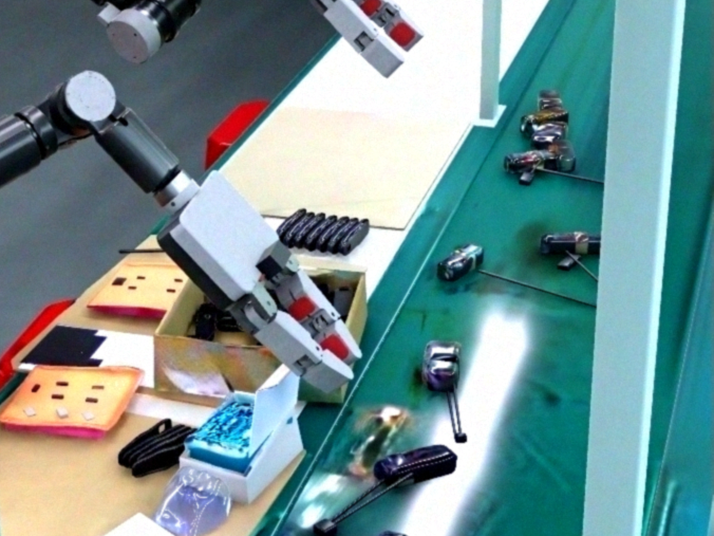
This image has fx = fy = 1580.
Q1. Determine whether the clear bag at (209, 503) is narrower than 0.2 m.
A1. yes

